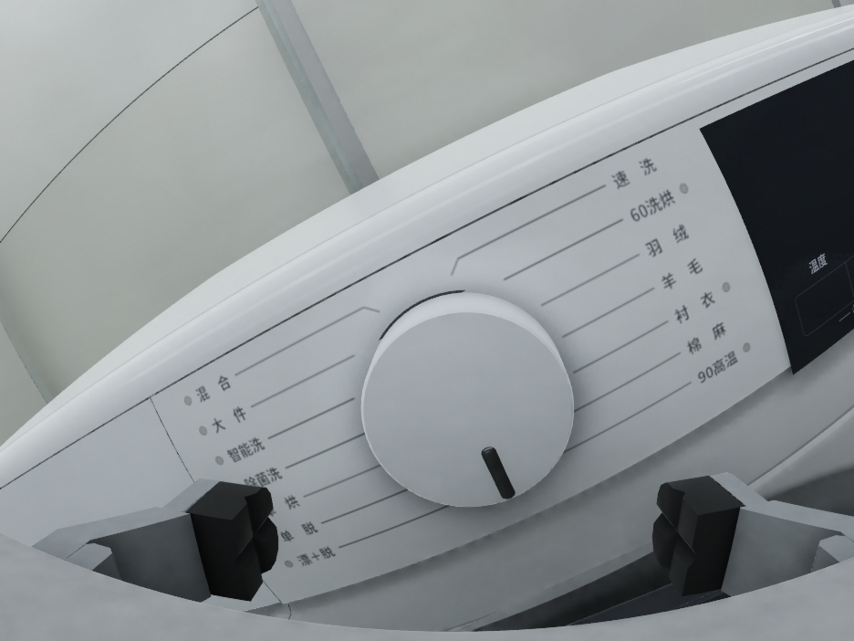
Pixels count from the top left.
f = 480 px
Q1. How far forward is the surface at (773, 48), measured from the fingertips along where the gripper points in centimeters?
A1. 4.9

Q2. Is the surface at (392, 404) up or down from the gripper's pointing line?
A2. up

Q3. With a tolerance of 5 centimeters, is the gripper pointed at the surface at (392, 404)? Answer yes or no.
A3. Yes

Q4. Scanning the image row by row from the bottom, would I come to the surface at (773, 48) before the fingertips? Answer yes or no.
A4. No

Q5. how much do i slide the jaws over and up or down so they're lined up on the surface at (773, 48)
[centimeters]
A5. 10.7 to the right, 12.7 up

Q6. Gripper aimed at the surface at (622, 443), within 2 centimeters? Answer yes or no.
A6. No

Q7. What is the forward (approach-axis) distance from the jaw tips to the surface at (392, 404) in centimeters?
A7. 2.4

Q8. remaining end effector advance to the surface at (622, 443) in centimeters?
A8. 4.7

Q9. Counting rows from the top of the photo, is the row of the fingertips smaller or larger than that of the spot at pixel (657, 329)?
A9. Larger

